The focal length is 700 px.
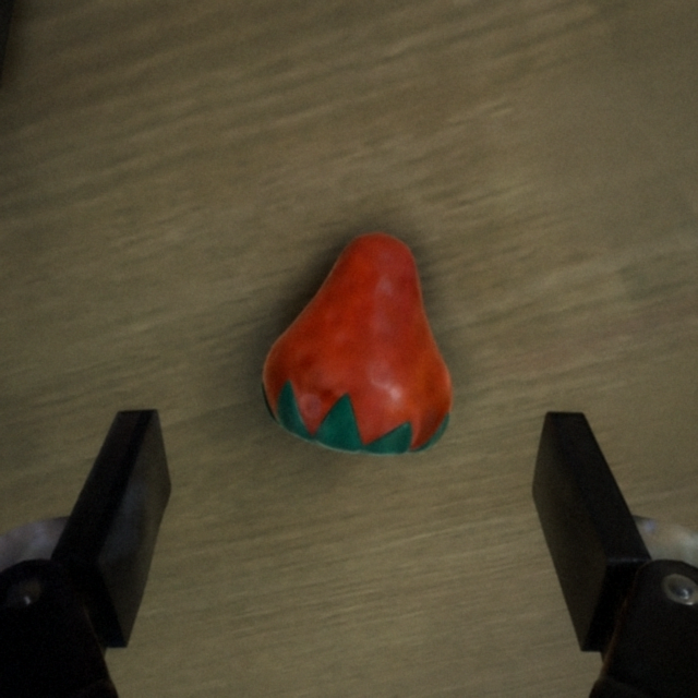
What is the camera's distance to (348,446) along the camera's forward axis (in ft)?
0.49

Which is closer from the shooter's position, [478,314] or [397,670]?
[478,314]

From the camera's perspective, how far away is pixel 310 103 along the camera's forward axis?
0.506ft

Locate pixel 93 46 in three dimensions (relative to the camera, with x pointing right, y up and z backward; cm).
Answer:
(-5.4, 6.4, -14.8)

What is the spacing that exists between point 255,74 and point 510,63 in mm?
55

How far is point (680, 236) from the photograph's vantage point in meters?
0.17

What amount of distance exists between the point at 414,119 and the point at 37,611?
121mm

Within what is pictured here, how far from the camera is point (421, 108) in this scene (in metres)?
0.15

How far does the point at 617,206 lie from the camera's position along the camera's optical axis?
16.7 centimetres

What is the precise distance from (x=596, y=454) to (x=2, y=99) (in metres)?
0.14

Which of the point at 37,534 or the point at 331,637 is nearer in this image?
the point at 37,534

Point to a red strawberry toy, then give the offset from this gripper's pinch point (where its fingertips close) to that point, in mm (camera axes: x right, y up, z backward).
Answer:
[345,389], offset (-2, 6, -2)

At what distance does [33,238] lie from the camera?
6.74 inches

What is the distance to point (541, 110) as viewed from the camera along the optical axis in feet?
0.51

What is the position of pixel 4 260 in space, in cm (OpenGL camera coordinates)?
(-8.6, 2.2, -17.4)

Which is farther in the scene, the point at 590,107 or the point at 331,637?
the point at 331,637

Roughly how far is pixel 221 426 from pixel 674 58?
14.6 cm

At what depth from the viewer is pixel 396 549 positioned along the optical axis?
229mm
